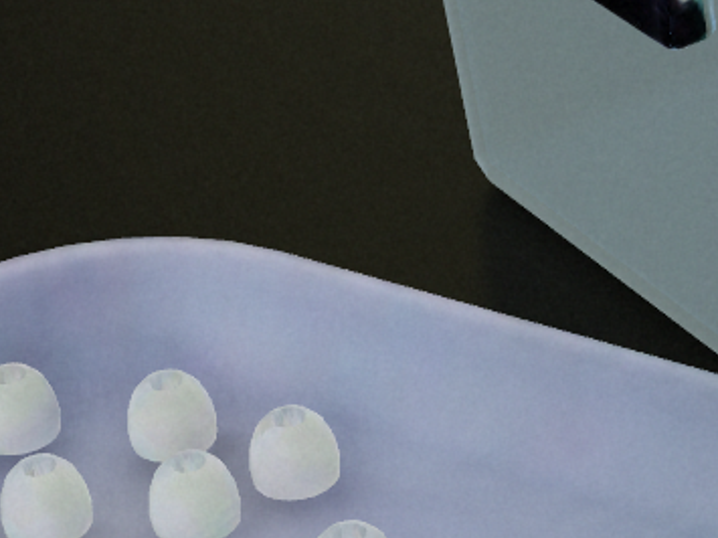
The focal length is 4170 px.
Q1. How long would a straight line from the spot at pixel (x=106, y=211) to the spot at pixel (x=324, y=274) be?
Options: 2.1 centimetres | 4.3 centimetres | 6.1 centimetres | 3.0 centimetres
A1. 6.1 centimetres

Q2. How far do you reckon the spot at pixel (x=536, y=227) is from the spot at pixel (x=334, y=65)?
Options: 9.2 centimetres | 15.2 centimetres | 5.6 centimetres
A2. 5.6 centimetres

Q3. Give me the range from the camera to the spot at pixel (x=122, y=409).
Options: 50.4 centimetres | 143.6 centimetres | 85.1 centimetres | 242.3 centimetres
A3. 50.4 centimetres

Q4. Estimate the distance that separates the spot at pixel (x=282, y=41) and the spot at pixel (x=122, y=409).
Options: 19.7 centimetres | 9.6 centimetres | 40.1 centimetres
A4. 9.6 centimetres

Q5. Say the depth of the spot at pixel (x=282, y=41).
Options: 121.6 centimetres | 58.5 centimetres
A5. 58.5 centimetres

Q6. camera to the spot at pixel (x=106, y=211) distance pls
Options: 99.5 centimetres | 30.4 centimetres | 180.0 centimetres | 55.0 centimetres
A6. 55.0 centimetres

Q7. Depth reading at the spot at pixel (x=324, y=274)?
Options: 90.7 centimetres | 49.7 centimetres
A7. 49.7 centimetres

